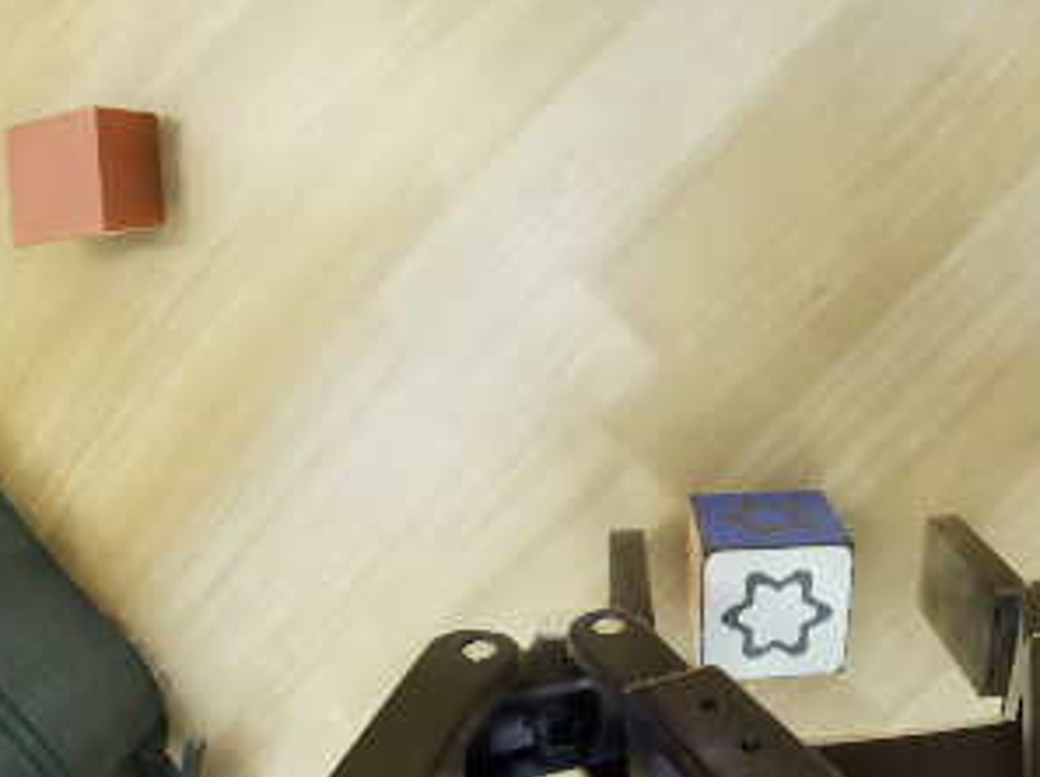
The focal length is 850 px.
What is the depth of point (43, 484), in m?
0.180
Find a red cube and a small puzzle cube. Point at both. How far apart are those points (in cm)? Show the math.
Red cube: pixel (50, 173), depth ≈ 13.9 cm
Small puzzle cube: pixel (758, 561), depth ≈ 15.4 cm
Offset across the image ≈ 15.8 cm
Depth offset = 15.4 - 13.9 = 1.5 cm
Total distance = sqrt(offset across the image^2 + depth offset^2) = sqrt(15.8^2 + 1.5^2) = 15.9 cm
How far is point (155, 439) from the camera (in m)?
0.178
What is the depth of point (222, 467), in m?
0.180
